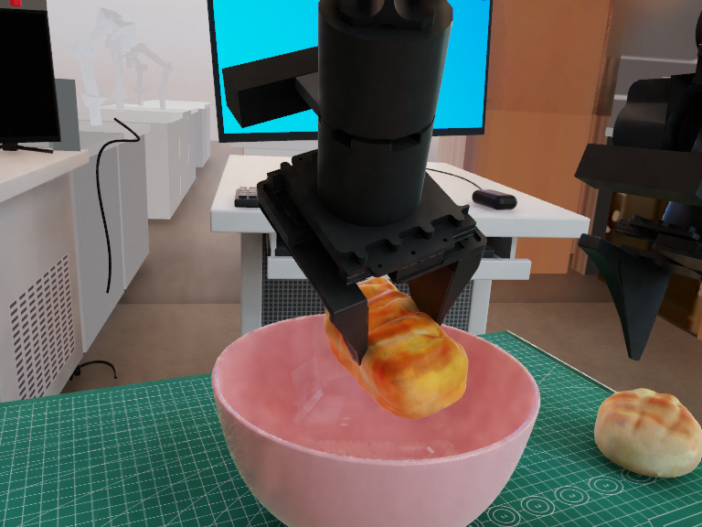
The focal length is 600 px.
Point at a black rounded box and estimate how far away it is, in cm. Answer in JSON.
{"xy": [498, 199], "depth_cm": 123.7}
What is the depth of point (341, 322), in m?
0.312
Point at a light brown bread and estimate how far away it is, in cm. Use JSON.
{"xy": [628, 440], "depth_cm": 44.3}
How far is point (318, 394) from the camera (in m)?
0.460
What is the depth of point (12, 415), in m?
0.485
